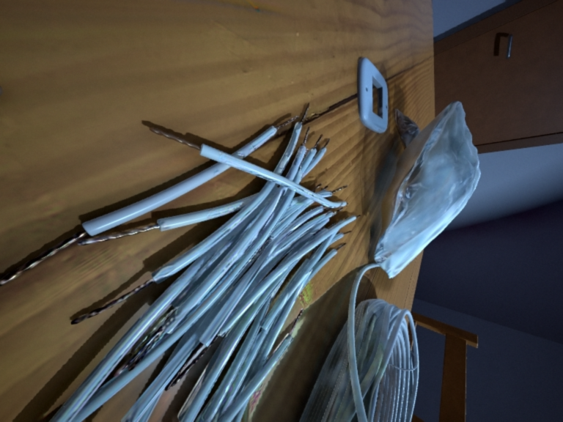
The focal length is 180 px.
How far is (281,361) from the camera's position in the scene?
11.2cm

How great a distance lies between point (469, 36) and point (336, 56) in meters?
2.030

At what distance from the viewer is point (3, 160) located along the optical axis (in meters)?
0.042

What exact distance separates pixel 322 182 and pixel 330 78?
0.275 feet

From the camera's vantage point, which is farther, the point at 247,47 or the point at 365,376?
the point at 365,376

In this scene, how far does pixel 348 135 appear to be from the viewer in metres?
0.165

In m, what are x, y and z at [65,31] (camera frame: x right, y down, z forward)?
(-0.058, -0.048, 0.048)

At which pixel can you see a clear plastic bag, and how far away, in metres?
[435, 168], 0.166 metres

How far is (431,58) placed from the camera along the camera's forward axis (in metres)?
0.512

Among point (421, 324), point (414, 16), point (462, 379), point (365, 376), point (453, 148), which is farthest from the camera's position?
point (421, 324)

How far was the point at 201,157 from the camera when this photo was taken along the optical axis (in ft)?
0.241

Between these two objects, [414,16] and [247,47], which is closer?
[247,47]

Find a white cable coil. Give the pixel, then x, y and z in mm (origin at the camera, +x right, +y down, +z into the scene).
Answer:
(355,392), at (42, 102, 99)

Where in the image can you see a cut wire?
[216, 156]

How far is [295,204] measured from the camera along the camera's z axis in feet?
0.352

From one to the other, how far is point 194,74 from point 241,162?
0.039 meters

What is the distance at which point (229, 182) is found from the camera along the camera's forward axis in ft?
0.271

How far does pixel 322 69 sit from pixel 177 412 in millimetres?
209

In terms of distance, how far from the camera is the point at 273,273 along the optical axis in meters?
0.091

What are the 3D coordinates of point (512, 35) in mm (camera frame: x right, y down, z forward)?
(1486, -1128, 1138)
